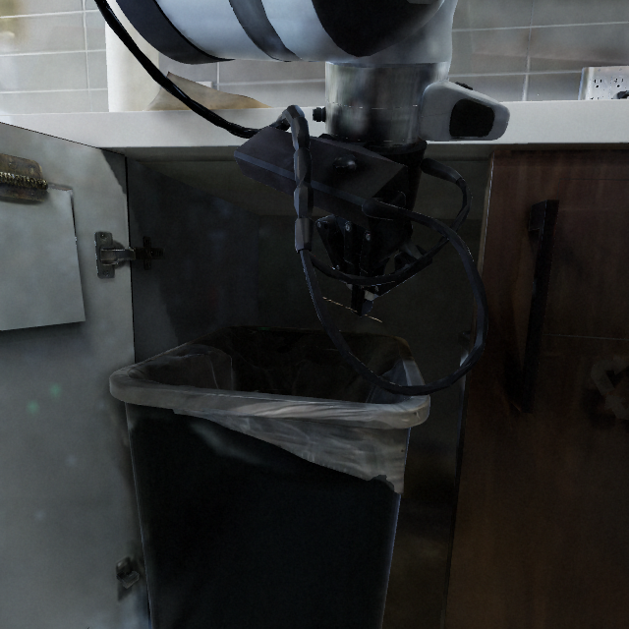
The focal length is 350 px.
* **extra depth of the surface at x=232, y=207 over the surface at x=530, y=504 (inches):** 15
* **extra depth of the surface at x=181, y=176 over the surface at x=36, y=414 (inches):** 6
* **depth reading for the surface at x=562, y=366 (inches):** 16
